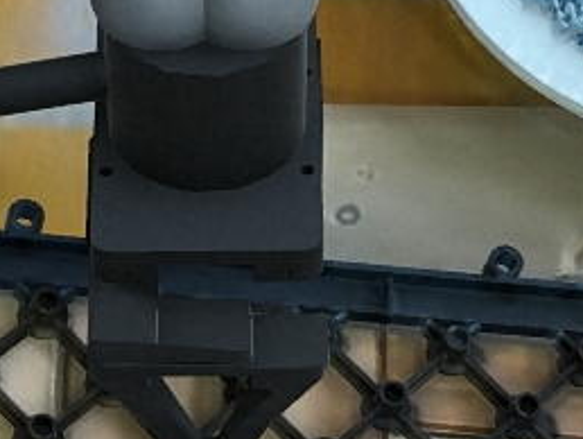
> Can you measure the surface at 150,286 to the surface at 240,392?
Approx. 10.8 cm.
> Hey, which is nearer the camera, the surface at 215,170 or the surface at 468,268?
The surface at 215,170.
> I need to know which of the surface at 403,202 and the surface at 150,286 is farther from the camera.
The surface at 403,202.
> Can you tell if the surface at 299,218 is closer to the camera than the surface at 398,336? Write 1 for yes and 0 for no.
1
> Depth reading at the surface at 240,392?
Approx. 97.3 cm.
